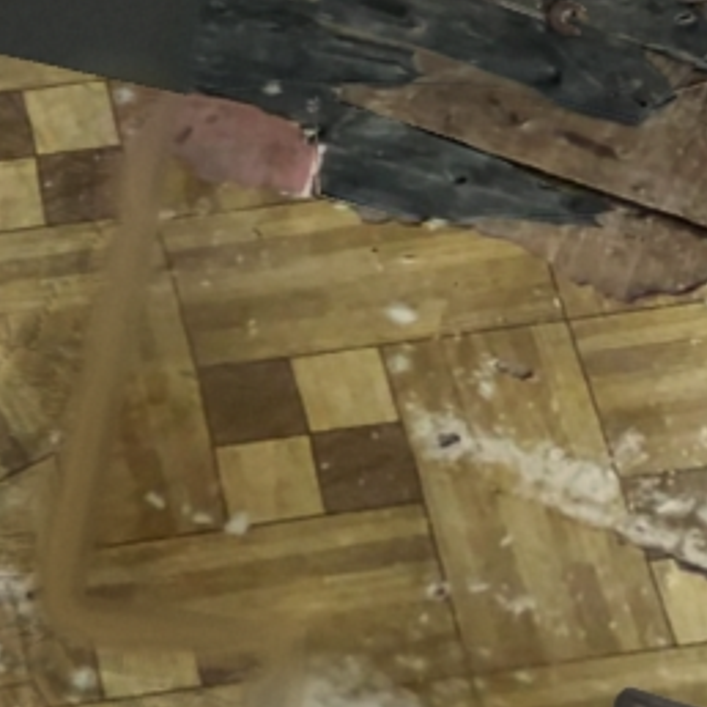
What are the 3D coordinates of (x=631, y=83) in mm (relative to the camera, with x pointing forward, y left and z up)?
(1365, -145, 140)

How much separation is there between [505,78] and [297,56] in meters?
0.110

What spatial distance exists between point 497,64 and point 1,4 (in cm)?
26.6

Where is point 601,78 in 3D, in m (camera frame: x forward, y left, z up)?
(1.367, -0.129, 0.143)

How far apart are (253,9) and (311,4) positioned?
0.101 ft

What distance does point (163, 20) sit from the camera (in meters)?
1.386

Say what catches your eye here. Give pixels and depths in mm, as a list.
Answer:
- dark grey mat [97,34]: 1381 mm

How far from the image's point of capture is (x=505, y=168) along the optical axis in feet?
4.384

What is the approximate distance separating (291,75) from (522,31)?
12.5cm

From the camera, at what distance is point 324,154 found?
4.398ft

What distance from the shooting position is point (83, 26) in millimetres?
1384

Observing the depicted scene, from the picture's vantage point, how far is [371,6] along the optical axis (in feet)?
4.565

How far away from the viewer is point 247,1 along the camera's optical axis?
54.85 inches

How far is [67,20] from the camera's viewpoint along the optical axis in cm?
138.6

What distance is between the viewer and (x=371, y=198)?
4.351ft
